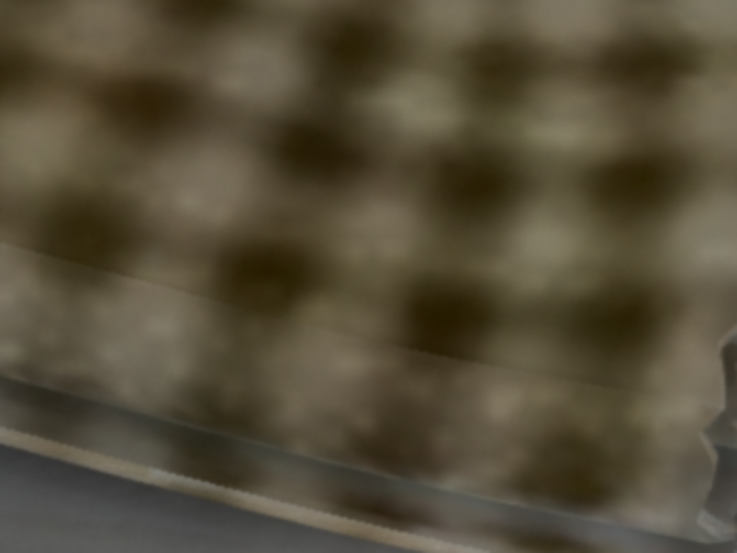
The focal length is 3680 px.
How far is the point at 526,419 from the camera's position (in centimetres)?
32.3

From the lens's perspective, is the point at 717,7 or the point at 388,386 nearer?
the point at 388,386

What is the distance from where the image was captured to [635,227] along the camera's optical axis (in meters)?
0.326

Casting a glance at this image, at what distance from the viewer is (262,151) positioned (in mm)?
335

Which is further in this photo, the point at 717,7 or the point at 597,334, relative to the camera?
the point at 717,7

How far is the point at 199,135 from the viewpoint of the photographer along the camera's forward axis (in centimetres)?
33.6

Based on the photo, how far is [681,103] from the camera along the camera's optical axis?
33.7cm

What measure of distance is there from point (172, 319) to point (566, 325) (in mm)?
36

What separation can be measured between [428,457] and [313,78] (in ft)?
0.124

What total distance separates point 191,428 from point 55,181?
31 millimetres

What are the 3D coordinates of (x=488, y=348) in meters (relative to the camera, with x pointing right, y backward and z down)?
(0.011, -0.323, 0.006)

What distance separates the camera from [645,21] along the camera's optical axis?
0.346 meters

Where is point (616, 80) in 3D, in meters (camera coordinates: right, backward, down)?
(0.023, -0.340, -0.018)

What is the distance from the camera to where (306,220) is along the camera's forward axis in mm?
330

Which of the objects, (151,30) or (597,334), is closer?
(597,334)

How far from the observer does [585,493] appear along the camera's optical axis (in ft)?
1.068

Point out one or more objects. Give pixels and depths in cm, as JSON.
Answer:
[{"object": "brown checked cloth", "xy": [266, 225], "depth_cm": 33.0}]

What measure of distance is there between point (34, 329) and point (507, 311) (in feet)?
0.144
